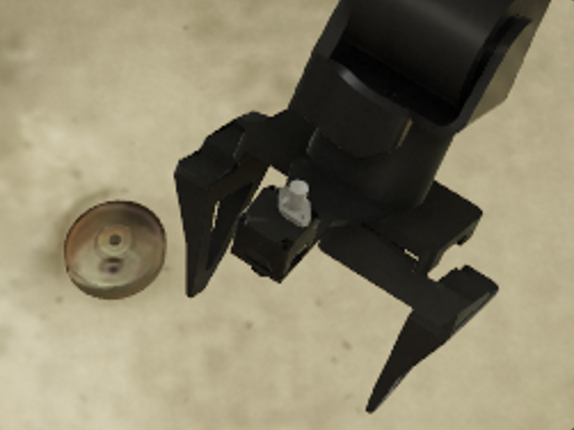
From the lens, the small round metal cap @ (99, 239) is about 2244 millimetres away.
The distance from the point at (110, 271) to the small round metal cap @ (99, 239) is 43 millimetres.
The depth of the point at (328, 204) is 740 millimetres.
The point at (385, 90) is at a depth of 746 millimetres.
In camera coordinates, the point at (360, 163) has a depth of 755 millimetres.
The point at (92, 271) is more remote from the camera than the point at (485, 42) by 1519 millimetres.
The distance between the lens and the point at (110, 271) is 2238 millimetres.
